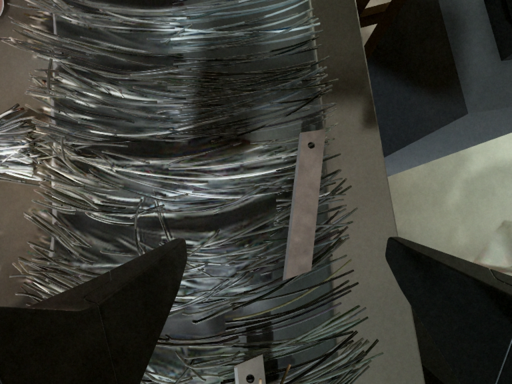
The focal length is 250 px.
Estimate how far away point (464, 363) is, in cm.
7.1
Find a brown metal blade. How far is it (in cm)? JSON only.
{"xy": [311, 167], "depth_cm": 17.7}
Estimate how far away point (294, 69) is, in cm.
19.5
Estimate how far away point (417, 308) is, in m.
0.088
